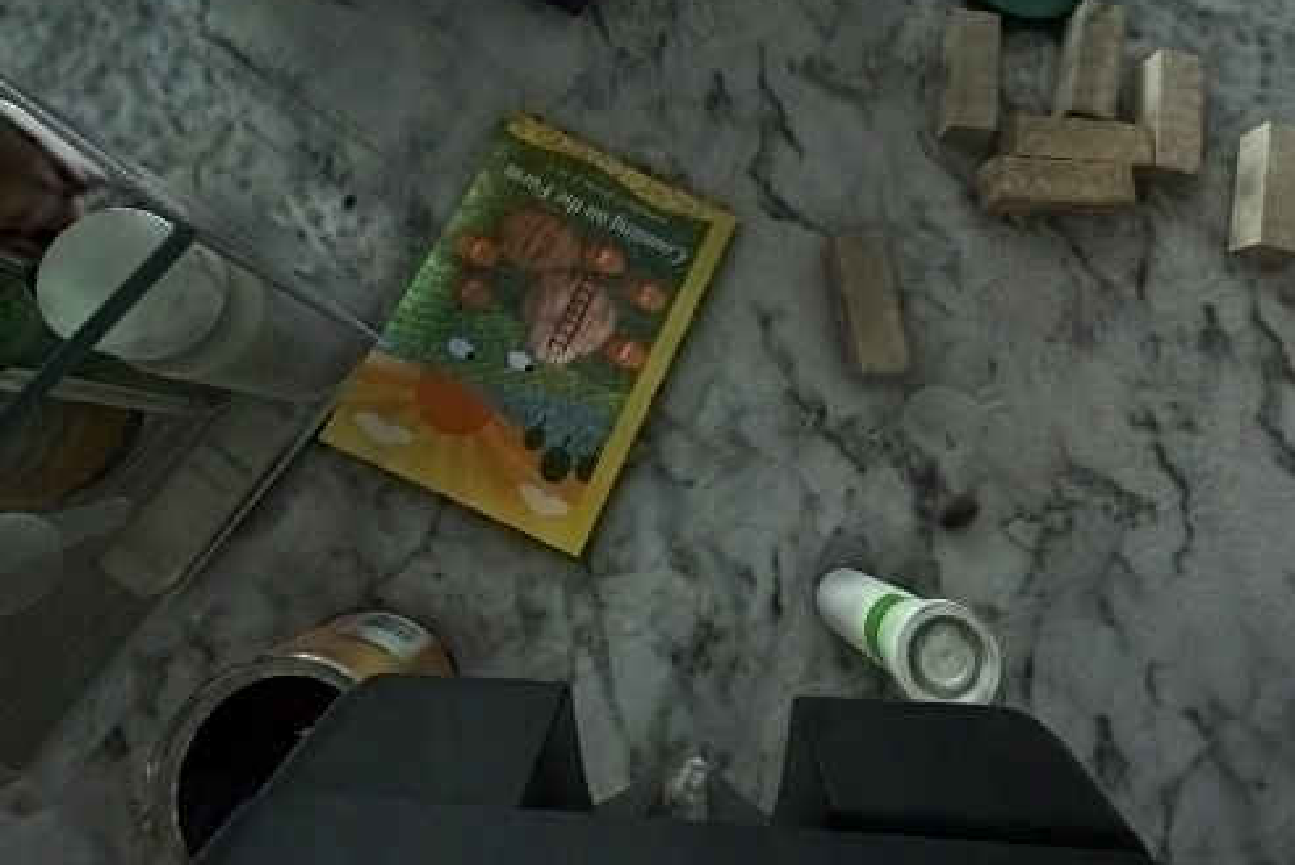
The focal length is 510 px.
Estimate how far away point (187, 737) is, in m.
0.18
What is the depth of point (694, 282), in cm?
26.4
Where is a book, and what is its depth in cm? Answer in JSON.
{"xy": [563, 237], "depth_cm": 26.2}
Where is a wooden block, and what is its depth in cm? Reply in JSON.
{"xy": [870, 282], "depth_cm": 25.9}
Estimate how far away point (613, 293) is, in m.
0.26
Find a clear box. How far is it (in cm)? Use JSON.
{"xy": [35, 627], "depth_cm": 17.9}
